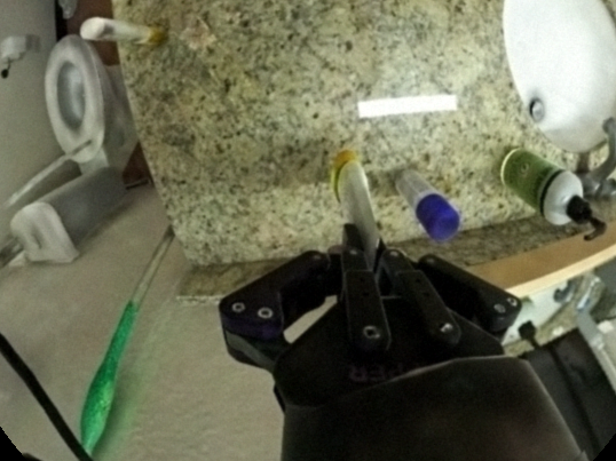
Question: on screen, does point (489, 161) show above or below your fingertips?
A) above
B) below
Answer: A

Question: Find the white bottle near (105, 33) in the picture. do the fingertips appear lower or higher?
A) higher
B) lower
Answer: B

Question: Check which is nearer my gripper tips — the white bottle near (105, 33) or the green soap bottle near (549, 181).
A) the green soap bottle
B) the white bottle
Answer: A

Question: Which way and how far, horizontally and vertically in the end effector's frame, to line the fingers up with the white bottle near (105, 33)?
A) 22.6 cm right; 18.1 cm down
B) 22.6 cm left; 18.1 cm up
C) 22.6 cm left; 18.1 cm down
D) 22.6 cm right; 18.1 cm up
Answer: B

